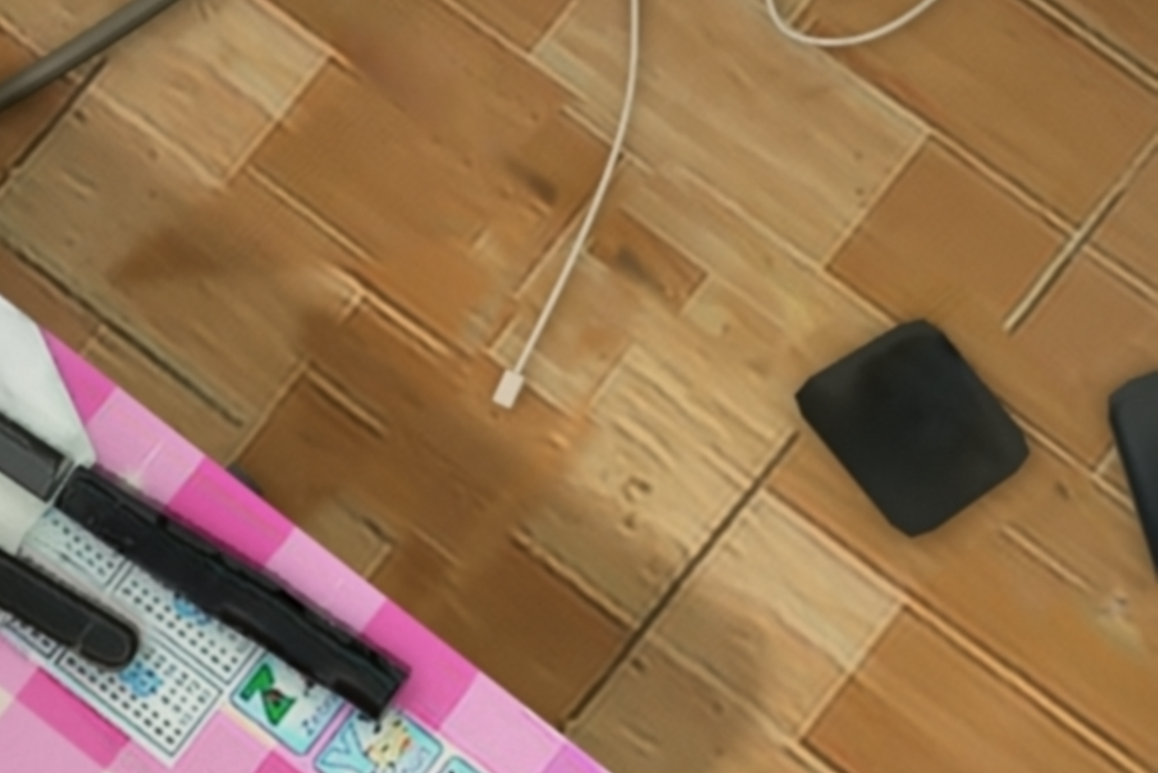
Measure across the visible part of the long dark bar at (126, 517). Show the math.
True size: about 1.9 cm
Edge pixels: (109, 545), (137, 500)
Size in pixels = sqrt((137 - 109)^2 + (545 - 500)^2) = 53 px
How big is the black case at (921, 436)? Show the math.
True size: about 9.2 cm
Edge pixels: (853, 351), (974, 503)
Size in pixels = sqrt((974 - 853)^2 + (503 - 351)^2) = 194 px
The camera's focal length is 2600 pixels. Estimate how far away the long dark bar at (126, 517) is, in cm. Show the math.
Distance from the camera = focal length * true size / size in pixels = 2600 * 1.9 / 53 = 93.2 cm
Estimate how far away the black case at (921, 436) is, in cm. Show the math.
Distance from the camera = focal length * true size / size in pixels = 2600 * 9.2 / 194 = 123.3 cm
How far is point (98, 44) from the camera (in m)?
1.292
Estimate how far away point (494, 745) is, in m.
0.900
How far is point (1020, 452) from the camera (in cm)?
122.2
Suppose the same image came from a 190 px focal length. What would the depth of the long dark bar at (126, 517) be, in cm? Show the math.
Distance from the camera = focal length * true size / size in pixels = 190 * 1.9 / 53 = 6.8 cm
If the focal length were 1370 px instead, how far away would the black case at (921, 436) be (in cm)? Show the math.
Distance from the camera = focal length * true size / size in pixels = 1370 * 9.2 / 194 = 65.0 cm
